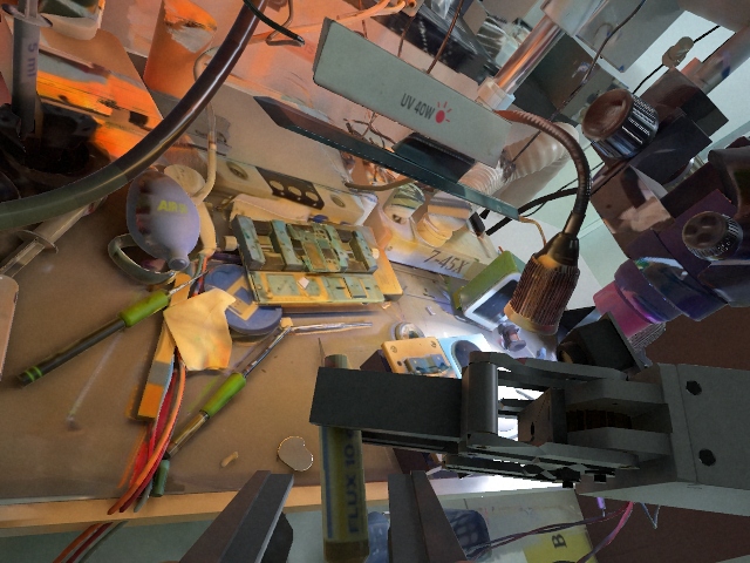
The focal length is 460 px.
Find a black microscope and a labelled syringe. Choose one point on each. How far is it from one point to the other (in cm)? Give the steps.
Black microscope: at (703, 237), depth ~ 32.1 cm
Labelled syringe: at (347, 493), depth ~ 18.1 cm
Gap across the image ~ 26.6 cm
Depth gap = 32.1 - 18.1 = 14.0 cm
Distance = sqrt(gap across the image**2 + depth gap**2) = sqrt(26.6**2 + 14.0**2) = 30.1 cm
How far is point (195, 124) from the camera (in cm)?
48.6
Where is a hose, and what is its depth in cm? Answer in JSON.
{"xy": [104, 182], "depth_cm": 33.8}
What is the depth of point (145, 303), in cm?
35.5
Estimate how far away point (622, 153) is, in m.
0.43
